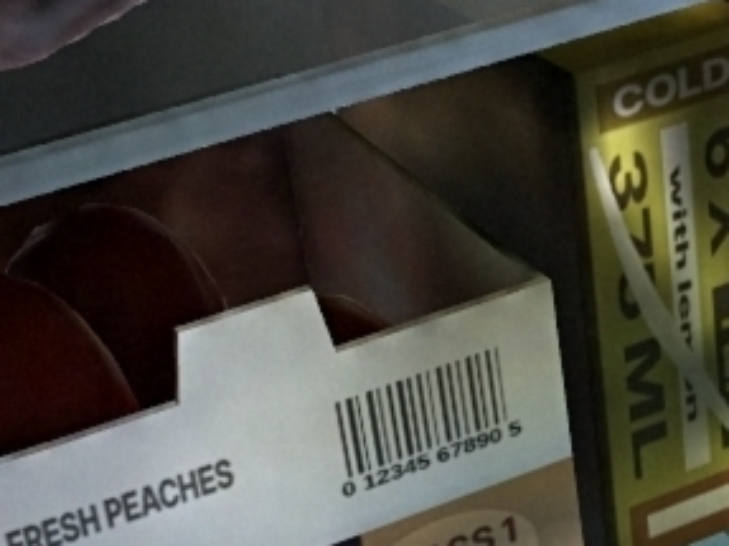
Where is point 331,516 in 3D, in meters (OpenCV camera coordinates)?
(-0.008, 0.056, 0.499)

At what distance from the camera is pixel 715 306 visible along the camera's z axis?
54.1 centimetres

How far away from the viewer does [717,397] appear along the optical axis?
1.808ft

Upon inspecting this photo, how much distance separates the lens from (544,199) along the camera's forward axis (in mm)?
528

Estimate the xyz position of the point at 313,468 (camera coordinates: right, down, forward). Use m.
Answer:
(-0.012, 0.045, 0.493)

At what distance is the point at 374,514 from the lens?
50.4 centimetres

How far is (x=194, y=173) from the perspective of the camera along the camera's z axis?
2.139 feet

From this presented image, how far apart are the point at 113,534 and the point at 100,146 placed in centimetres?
12.7

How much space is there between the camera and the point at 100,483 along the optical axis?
0.472 metres

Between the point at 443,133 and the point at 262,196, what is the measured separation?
10.3cm

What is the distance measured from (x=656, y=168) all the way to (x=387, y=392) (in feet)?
0.288

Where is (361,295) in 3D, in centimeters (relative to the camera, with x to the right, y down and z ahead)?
(-0.1, 0.7, 63.4)

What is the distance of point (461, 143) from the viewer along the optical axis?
567mm

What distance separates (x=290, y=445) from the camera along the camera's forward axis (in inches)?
19.21

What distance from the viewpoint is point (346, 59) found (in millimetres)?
399

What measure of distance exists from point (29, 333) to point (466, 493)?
0.110 m
